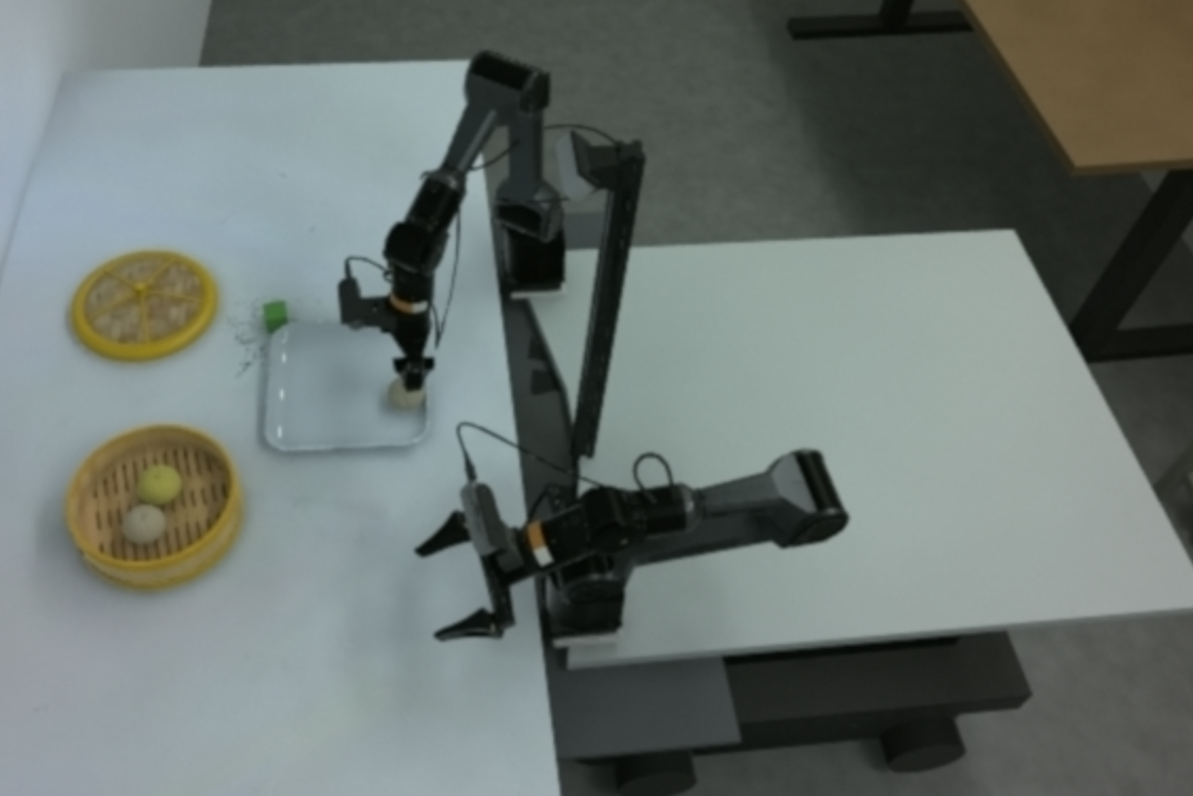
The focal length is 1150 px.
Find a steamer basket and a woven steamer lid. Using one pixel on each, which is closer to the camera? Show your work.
Steamer basket: at (195, 554), depth: about 142.2 cm
Woven steamer lid: at (125, 317), depth: about 168.7 cm
Compare the depths: 142.2 < 168.7
Closer: steamer basket
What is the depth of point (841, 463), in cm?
166.4
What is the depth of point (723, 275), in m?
1.891
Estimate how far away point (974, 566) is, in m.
1.566
